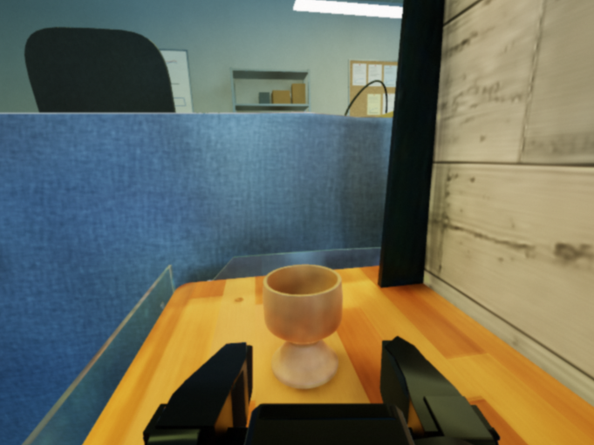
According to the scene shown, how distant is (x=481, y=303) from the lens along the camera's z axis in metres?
0.21

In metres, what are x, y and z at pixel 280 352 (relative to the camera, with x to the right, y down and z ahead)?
(-0.010, 0.080, 0.179)

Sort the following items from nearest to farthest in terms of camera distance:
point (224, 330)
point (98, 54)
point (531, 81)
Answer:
1. point (531, 81)
2. point (224, 330)
3. point (98, 54)

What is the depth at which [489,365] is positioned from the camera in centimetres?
17.4

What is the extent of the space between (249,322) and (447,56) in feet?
0.88

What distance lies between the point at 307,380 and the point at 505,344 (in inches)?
5.46

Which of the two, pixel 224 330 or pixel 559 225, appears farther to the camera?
pixel 224 330

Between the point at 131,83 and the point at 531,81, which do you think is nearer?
the point at 531,81

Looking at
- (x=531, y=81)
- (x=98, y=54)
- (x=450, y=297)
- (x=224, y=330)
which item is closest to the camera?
(x=531, y=81)

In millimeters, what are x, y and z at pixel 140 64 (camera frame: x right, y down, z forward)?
(-559, -569, 1076)

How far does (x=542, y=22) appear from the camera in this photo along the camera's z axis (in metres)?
0.16

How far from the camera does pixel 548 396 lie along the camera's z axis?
0.490 ft

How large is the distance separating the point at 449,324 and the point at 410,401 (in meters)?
0.16

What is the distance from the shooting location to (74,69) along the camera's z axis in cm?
105.6

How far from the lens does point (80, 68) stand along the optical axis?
1.06 meters

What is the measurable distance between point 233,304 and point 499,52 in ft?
0.90

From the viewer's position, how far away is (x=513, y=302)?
0.19m

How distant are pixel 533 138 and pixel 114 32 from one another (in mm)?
1303

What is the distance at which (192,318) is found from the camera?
0.24 metres

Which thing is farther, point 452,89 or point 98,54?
point 98,54

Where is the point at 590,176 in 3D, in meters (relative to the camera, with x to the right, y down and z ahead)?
(0.144, -0.022, 0.138)

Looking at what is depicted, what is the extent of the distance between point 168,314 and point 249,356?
0.538ft

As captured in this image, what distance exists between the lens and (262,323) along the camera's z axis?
23.1cm
